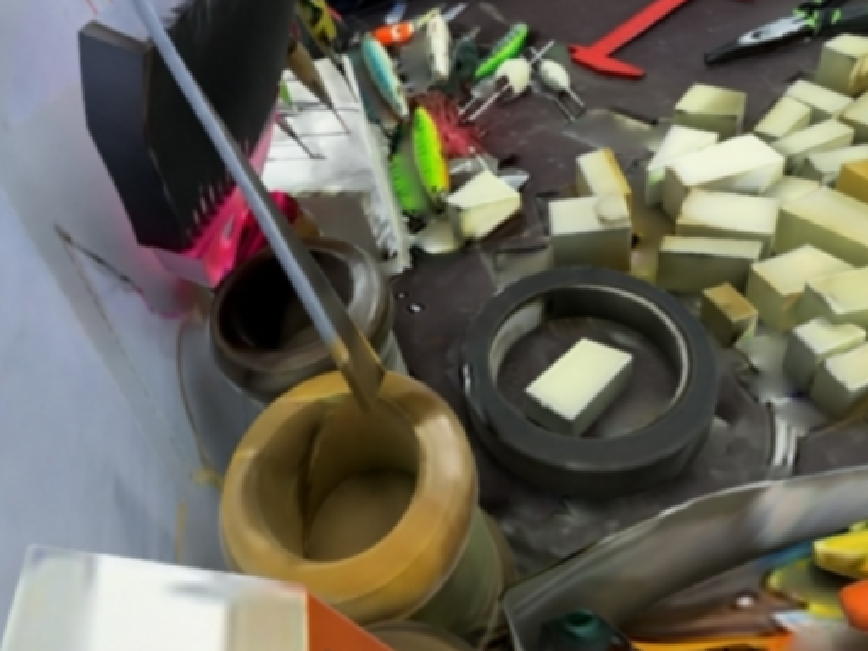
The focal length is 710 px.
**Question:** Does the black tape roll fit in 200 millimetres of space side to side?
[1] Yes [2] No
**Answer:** [1] Yes

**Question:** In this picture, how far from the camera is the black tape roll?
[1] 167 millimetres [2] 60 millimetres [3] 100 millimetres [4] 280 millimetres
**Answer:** [4] 280 millimetres

